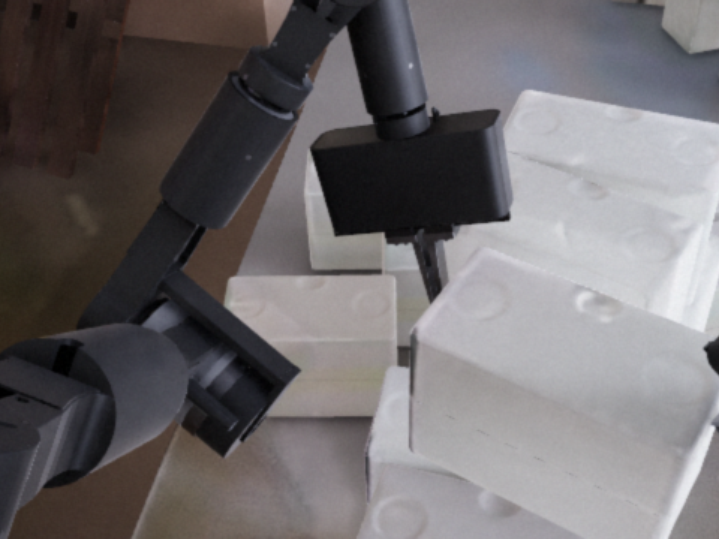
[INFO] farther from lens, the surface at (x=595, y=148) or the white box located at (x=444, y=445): surface at (x=595, y=148)
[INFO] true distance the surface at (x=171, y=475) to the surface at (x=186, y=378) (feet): 2
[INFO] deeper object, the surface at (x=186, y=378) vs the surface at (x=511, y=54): surface at (x=511, y=54)
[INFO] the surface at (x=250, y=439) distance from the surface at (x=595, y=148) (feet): 2
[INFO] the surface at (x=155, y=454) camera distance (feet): 8
